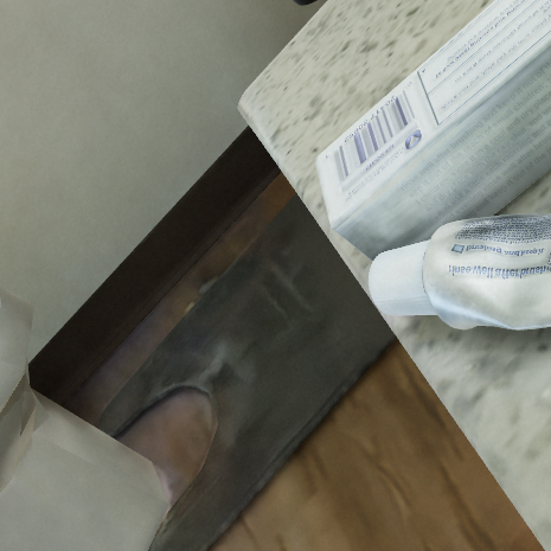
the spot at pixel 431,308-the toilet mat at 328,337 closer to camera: the spot at pixel 431,308
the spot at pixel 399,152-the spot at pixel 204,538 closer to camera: the spot at pixel 399,152
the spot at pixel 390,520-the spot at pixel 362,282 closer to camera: the spot at pixel 362,282
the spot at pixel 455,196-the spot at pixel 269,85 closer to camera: the spot at pixel 455,196
